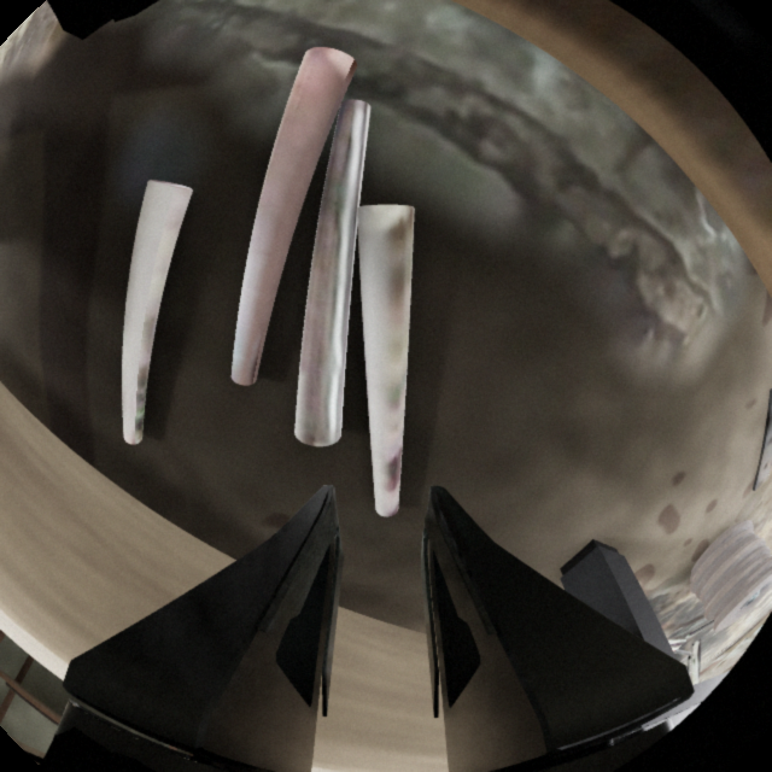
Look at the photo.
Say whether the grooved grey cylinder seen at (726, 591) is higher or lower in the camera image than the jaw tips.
lower
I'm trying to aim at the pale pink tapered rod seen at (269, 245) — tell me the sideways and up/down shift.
left by 4.6 centimeters, then up by 6.8 centimeters
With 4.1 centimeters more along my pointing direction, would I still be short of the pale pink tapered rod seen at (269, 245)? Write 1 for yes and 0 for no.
1
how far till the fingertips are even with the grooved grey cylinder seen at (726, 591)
1.1 centimeters
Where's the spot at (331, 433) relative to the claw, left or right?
left
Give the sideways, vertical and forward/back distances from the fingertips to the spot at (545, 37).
right by 7.6 centimeters, then up by 17.8 centimeters, then forward by 8.0 centimeters
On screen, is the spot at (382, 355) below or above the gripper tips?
above
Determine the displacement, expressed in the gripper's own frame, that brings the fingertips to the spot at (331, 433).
left by 2.4 centimeters, then down by 1.8 centimeters, then forward by 6.7 centimeters
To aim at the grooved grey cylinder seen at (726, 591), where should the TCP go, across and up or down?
right by 34.5 centimeters, then down by 19.7 centimeters
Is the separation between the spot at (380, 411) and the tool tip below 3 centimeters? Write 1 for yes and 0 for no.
0
